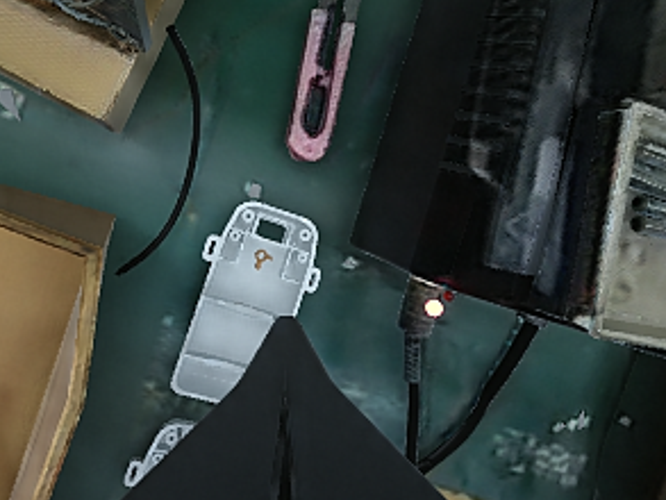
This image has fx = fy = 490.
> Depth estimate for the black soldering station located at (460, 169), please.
Its depth is about 171 millimeters.
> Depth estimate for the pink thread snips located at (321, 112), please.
Its depth is about 223 millimeters.
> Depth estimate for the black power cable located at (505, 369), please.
Its depth is about 255 millimeters.
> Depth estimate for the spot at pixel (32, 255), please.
Its depth is about 193 millimeters.
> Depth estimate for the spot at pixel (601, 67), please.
Its depth is about 158 millimeters.
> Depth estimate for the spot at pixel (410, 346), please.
Its depth is about 227 millimeters.
